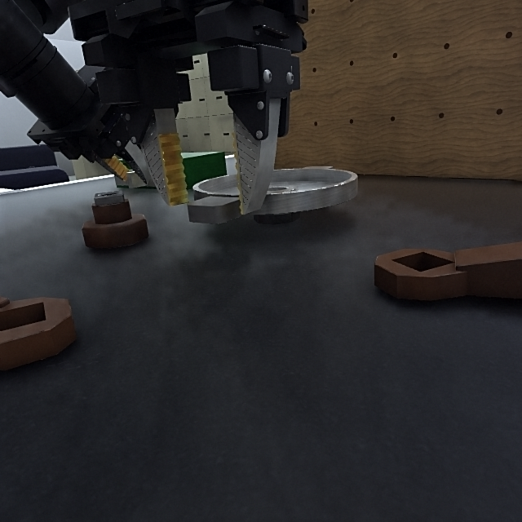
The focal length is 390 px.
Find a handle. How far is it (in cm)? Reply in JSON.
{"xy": [462, 269], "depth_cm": 14.3}
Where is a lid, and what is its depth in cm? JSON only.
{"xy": [315, 183], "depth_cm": 31.3}
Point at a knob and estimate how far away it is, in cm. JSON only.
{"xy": [112, 224], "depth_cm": 24.7}
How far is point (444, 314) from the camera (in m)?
0.138
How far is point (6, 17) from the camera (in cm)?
30.7
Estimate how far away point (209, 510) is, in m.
0.074
